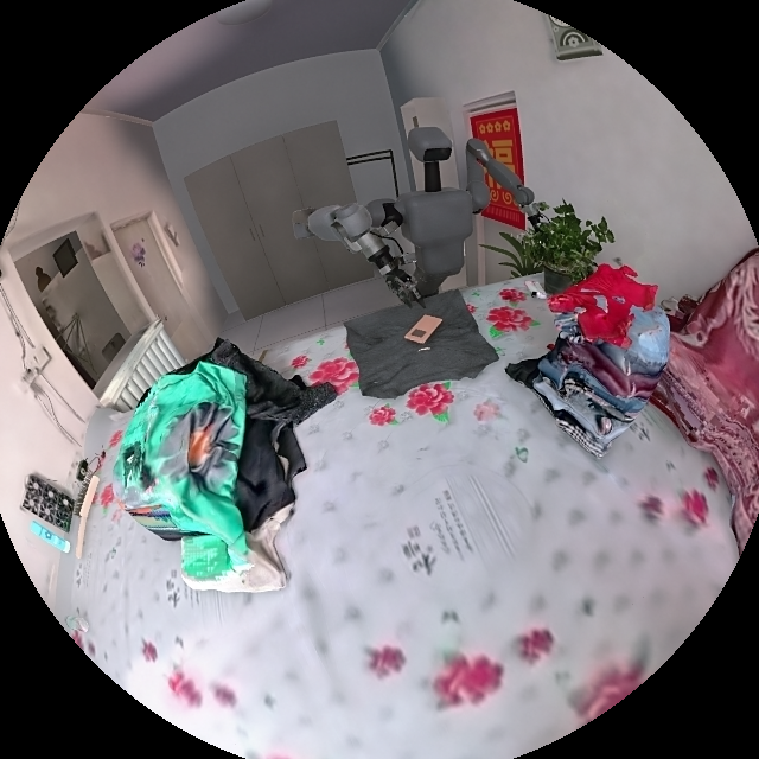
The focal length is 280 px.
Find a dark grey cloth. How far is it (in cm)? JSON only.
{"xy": [407, 369], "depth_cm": 88.2}
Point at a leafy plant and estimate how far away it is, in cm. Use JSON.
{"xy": [557, 253], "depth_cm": 87.7}
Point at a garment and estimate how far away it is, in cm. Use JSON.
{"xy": [238, 561], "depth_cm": 45.8}
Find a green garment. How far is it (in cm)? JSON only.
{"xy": [171, 461], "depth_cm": 50.1}
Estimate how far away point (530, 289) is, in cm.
105.0
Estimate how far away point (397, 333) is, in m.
1.010
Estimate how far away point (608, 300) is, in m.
0.445
